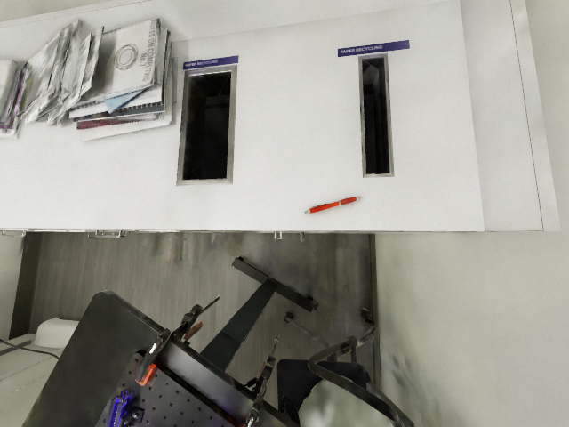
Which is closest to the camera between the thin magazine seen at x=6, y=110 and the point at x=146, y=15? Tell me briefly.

The point at x=146, y=15 is the nearer one.

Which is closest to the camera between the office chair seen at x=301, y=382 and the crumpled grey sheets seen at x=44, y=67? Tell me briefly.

The crumpled grey sheets is the nearer one.

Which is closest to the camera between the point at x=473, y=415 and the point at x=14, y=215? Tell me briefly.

The point at x=473, y=415 is the nearer one.

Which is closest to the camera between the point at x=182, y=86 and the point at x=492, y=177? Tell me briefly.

The point at x=492, y=177 is the nearer one.

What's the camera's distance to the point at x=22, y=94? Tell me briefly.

I'd say 0.605 metres.

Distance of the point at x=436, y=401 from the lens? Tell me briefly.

Its depth is about 0.589 metres.

